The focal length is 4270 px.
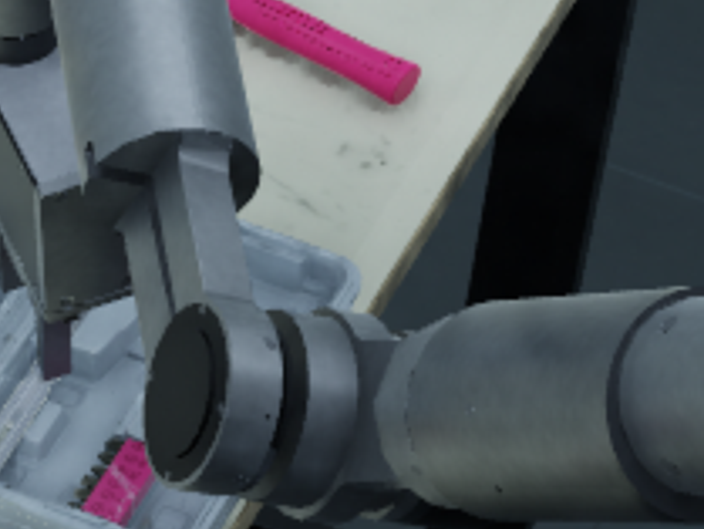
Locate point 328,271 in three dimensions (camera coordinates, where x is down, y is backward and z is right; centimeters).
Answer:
(0.3, -186.2, -1.0)

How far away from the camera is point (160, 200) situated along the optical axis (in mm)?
1400

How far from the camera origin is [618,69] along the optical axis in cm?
233.6

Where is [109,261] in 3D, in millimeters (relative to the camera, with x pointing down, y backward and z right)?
(-1, -1622, -92)

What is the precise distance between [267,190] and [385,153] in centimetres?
6.1

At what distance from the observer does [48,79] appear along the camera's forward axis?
1.611 metres

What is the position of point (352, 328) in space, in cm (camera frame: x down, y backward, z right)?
(2.0, -136.7, 0.0)

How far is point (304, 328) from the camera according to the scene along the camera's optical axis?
1.361 m

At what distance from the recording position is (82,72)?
1.421 metres

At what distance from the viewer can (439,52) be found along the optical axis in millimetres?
2002

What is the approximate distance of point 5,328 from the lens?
1.814 m

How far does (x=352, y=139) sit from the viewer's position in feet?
6.406

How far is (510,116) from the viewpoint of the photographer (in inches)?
93.30
